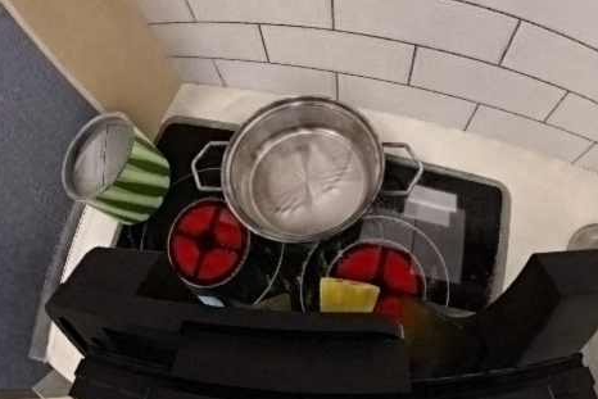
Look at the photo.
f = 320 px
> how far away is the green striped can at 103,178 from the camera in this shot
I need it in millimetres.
About 167 mm from the camera.
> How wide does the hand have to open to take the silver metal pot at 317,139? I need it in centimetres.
I'd put it at 9.9 cm.
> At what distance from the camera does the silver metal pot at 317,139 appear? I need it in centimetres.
Its depth is about 22.4 cm.
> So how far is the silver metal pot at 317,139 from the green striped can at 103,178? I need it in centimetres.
Around 15.0 cm.
